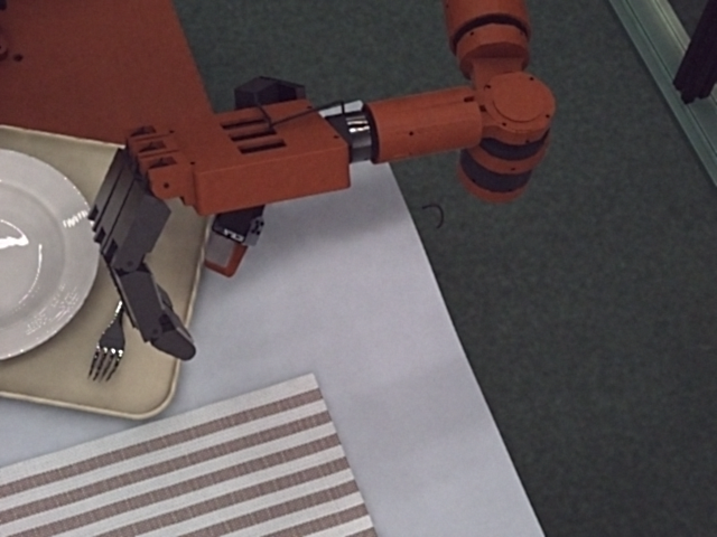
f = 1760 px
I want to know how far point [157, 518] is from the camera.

Around 149 cm.

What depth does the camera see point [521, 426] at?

225 cm.

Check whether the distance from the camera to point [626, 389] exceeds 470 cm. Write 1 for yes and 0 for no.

0

